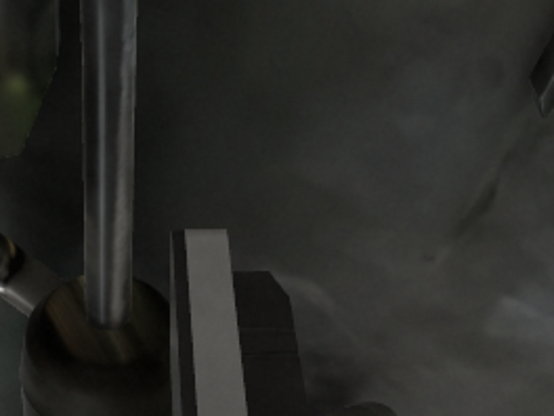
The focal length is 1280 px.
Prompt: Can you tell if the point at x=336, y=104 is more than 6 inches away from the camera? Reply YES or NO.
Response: YES

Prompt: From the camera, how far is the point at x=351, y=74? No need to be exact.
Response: approximately 8 inches

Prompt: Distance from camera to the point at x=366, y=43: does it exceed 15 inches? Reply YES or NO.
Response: NO

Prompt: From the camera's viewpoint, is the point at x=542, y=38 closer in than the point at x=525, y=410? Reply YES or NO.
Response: YES

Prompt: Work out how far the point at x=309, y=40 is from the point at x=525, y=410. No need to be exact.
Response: approximately 3 inches

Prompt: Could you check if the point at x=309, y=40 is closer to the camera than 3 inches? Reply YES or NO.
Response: NO

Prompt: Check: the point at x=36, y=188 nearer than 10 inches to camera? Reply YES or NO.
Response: YES

